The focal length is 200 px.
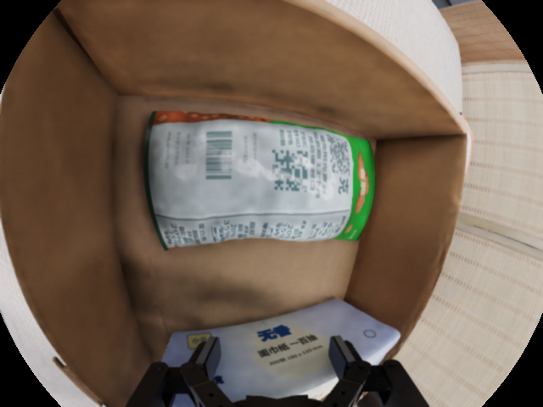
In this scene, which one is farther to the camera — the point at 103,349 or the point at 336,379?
the point at 336,379

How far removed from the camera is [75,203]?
0.065 metres

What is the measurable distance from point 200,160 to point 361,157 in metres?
0.133

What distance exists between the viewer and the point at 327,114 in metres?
0.148

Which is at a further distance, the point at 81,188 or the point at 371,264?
the point at 371,264

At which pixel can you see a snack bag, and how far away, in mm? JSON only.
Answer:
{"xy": [327, 199], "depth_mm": 136}

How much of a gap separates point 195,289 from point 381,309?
19.6 cm

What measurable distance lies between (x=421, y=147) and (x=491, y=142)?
51.8 cm

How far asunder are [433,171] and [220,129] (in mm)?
178

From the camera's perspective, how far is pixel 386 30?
17.5cm

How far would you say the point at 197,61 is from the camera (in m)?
0.075

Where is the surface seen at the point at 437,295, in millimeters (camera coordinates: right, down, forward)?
(441, 245, 368)

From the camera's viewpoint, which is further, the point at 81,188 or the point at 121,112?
the point at 121,112

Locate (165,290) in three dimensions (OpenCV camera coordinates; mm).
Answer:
(-89, 73, 143)

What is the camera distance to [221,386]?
0.097 metres

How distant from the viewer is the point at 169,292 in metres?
0.145

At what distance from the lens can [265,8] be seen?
0.043 metres

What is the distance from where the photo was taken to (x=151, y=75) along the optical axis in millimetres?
82
